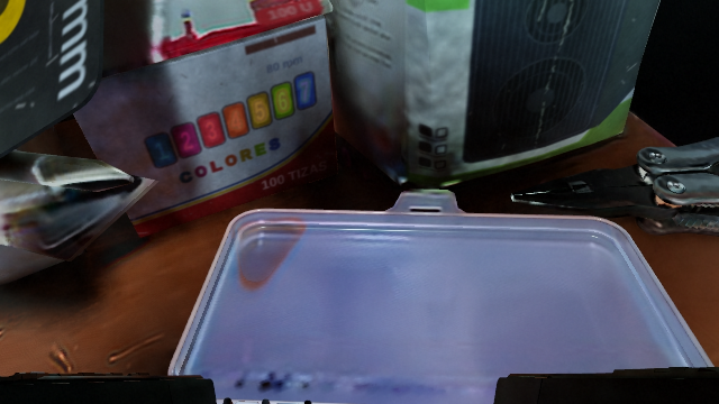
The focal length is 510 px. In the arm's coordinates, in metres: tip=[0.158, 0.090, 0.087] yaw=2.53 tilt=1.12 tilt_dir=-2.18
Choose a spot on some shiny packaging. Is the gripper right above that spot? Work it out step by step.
Shiny packaging: at (65, 194)
Spot straight below the gripper: below the image
Offset right in the image ~ -0.087 m
Offset up in the image ~ 0.070 m
Image right, in the arm's axes = (cos(yaw), sin(yaw)) = (cos(2.53), sin(2.53)) = (-0.819, 0.574)
Image up, in the arm's axes = (-sin(yaw), cos(yaw)) = (-0.574, -0.819)
Move = offset right * image right + offset up * image up = -0.087 * (-0.819, 0.574) + 0.070 * (-0.574, -0.819) = (0.031, -0.107) m
Target = tip + move = (0.158, 0.090) + (0.031, -0.107) = (0.189, -0.017) m
Length of the move = sqrt(0.031**2 + (-0.107)**2) = 0.111 m
Lined up (within 0.02 m)? 0.111 >= 0.02, so no
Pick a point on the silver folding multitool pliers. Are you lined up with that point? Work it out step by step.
Silver folding multitool pliers: at (660, 209)
Spot straight below the gripper: below the image
Offset right in the image ~ 0.119 m
Offset up in the image ~ 0.099 m
Image right, in the arm's axes = (cos(yaw), sin(yaw)) = (cos(2.53), sin(2.53)) = (-0.819, 0.574)
Image up, in the arm's axes = (-sin(yaw), cos(yaw)) = (-0.574, -0.819)
Move = offset right * image right + offset up * image up = 0.119 * (-0.819, 0.574) + 0.099 * (-0.574, -0.819) = (-0.154, -0.013) m
Target = tip + move = (0.158, 0.090) + (-0.154, -0.013) = (0.004, 0.077) m
Length of the move = sqrt((-0.154)**2 + (-0.013)**2) = 0.155 m
Lined up (within 0.02 m)? 0.155 >= 0.02, so no
